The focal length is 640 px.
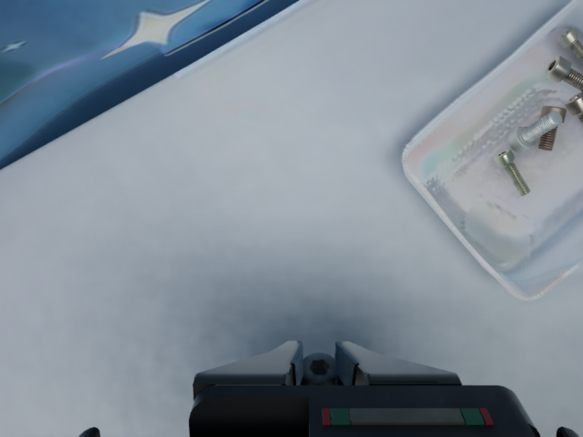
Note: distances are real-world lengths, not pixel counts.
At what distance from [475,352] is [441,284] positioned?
0.044 m

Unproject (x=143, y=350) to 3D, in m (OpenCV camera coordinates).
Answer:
(-0.085, 0.076, 0.370)

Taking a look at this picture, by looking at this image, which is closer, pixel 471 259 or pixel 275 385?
pixel 275 385

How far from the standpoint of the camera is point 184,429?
371 mm

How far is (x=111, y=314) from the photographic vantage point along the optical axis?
0.369 m

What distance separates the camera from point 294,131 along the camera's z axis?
364 millimetres

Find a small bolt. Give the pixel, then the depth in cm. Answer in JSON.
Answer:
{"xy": [524, 190], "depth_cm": 35.4}

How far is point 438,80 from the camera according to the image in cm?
36.2

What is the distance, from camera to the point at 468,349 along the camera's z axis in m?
0.366

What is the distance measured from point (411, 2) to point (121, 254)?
0.717 ft

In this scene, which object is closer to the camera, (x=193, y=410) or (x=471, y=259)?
(x=193, y=410)

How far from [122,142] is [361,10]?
15.5 cm

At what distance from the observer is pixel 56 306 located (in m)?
0.370

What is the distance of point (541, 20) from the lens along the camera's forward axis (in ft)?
1.182

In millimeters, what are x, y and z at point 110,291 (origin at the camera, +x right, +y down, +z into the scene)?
(-104, 42, 369)

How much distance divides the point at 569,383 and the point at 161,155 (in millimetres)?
269

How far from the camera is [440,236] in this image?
14.36 inches
